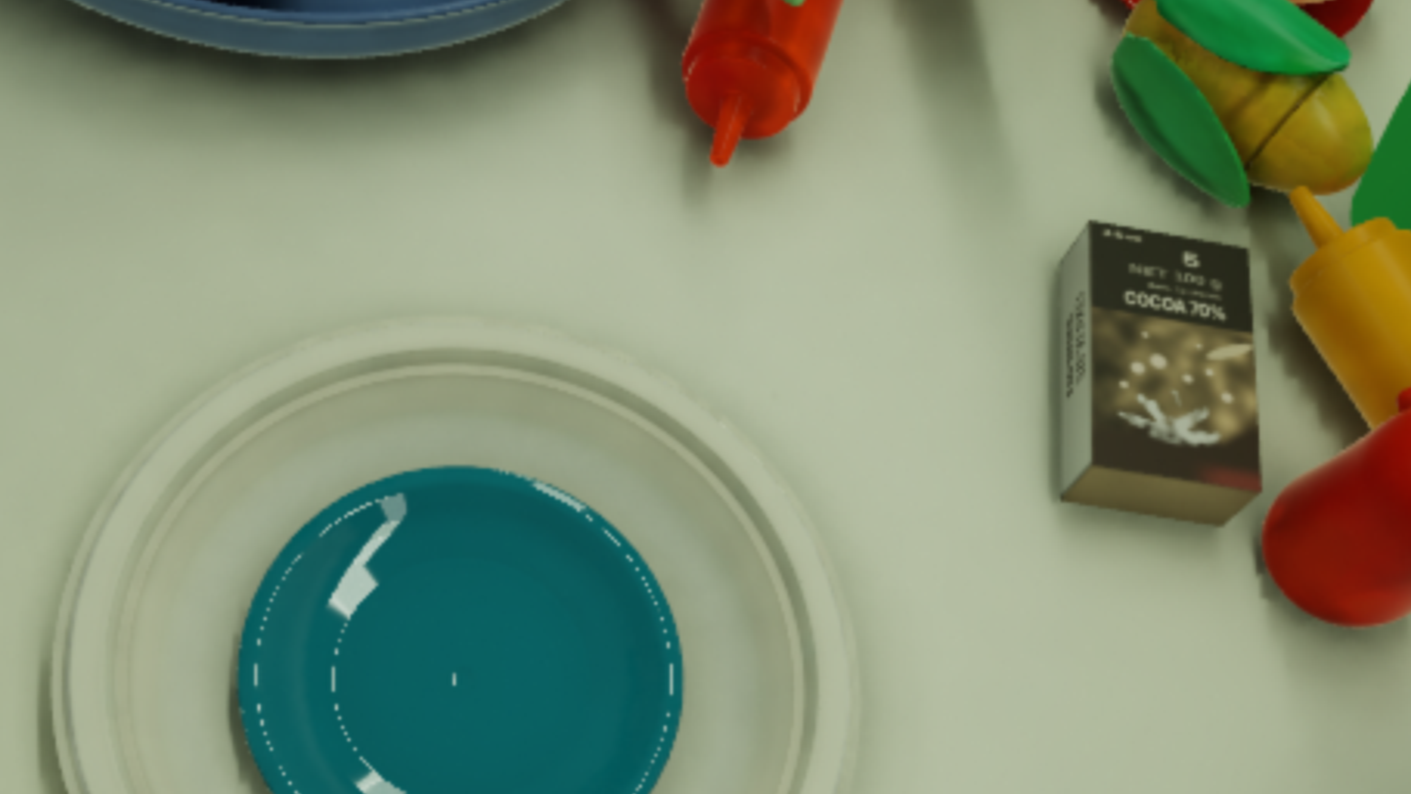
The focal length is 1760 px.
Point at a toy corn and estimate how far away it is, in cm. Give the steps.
Location: (1195, 54)
Endpoints: (1132, 10), (1357, 179)
Size in pixels = √((1357 - 1132)² + (179 - 10)²) = 281 px
True size ≈ 7.7 cm
Distance from the camera = focal length × true size / size in pixels = 1760 × 7.7 / 281 = 48.2 cm
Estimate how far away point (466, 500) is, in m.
0.41
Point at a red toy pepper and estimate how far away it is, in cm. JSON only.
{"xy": [1387, 531], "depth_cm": 41.5}
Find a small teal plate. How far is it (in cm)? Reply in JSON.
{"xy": [392, 686], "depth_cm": 39.7}
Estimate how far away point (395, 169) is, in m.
0.46
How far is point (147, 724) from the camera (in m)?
0.38
